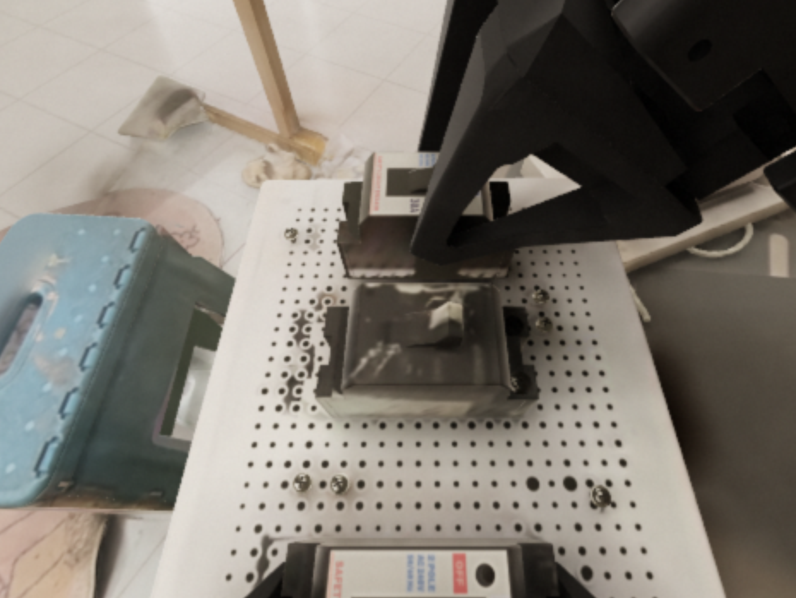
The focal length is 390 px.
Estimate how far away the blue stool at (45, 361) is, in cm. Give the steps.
Physical size ≈ 26.0 cm
Opposite edges: (5, 510), (85, 215)
Size in pixels = sqrt((85 - 5)^2 + (510 - 215)^2) = 306 px
Depth = focal length * physical size / size in pixels = 390 * 26.0 / 306 = 33.1 cm
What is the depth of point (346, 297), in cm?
15.3
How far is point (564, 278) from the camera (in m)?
0.157
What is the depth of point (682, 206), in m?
0.087
